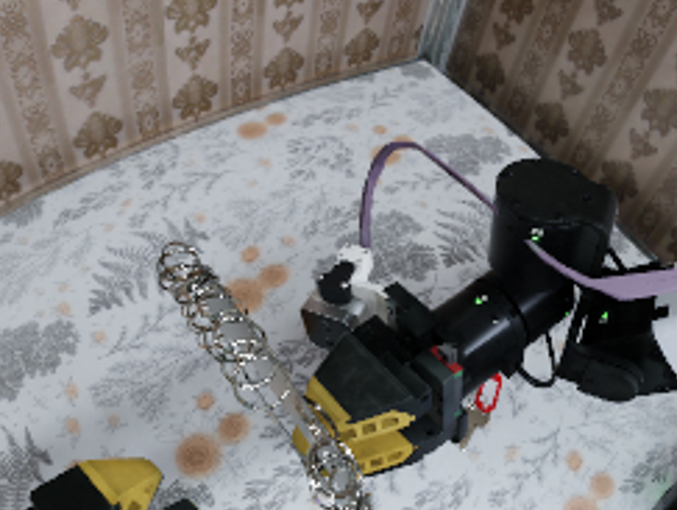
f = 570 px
How far does the point at (561, 422) lie from the point of view of this shot? Answer in centimetres.
Answer:
51.6
How far away does the point at (104, 171) sit from the point where this was shot? Answer in centimetres.
Answer:
67.5
What's the distance to the grey oval ring at pixel (352, 500) from the camera position? Answer in centimetres.
Answer:
19.9
How far away from the viewer does the point at (480, 224) sit? Answer in centimetres.
Answer:
67.6
